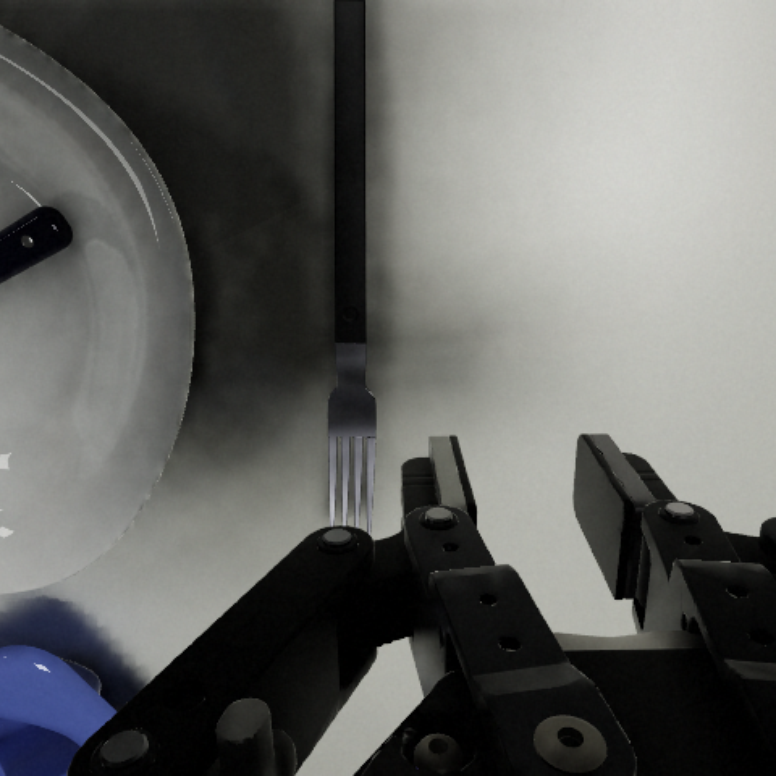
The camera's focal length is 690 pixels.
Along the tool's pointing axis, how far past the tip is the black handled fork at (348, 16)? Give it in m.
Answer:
Approx. 0.090 m.
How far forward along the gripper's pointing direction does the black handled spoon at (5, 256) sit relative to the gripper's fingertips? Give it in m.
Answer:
The black handled spoon at (5, 256): 0.088 m.
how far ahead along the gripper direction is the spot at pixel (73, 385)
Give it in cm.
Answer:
9.9 cm more.
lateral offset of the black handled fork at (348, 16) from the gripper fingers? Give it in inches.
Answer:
Maybe 1.7 in to the left.
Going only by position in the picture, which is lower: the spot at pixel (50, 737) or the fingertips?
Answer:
In the picture, the spot at pixel (50, 737) appears lower than the fingertips.
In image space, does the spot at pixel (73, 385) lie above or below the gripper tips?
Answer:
In the picture, the spot at pixel (73, 385) is above the gripper tips.
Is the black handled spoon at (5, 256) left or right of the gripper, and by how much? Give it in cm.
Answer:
It comes to 16.3 cm to the left.
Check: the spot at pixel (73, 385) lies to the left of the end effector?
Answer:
yes
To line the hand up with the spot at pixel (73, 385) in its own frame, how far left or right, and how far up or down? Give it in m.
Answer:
Move the gripper 0.152 m to the left and 0.011 m down.
